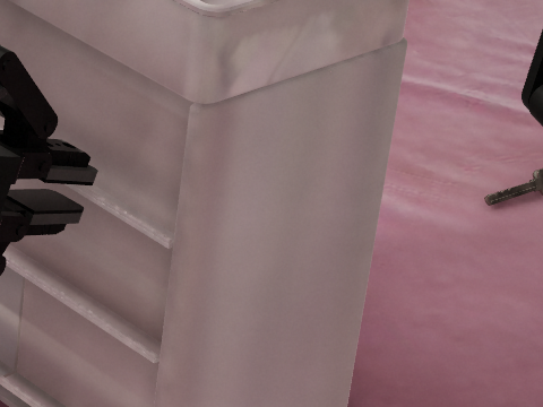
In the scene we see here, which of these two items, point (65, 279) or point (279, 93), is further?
point (65, 279)

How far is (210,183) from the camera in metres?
1.019

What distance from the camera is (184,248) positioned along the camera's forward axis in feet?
3.362

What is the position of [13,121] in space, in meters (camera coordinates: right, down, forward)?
(-0.108, -0.034, 1.004)

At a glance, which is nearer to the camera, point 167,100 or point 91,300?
point 167,100

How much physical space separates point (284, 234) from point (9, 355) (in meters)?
0.162

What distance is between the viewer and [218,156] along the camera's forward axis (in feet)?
3.330

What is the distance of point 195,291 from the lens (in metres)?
1.043

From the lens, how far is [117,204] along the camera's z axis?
3.452 ft

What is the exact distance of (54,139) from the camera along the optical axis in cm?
104.0

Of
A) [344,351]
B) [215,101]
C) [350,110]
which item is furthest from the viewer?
[344,351]

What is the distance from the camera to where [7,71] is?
960 mm

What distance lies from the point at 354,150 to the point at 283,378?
0.116 metres

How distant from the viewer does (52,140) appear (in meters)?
1.036

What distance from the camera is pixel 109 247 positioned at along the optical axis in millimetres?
1073

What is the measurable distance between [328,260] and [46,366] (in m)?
0.143

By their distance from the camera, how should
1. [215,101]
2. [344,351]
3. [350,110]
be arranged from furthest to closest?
[344,351], [350,110], [215,101]

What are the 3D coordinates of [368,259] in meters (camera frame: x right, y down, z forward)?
(0.045, 0.026, 1.131)

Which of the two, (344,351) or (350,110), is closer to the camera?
(350,110)

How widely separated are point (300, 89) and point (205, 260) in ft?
0.277

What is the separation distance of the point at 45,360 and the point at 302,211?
149mm

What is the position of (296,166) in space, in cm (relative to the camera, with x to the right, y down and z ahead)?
(1.1, -1.6, 105.8)

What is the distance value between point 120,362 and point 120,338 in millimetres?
26
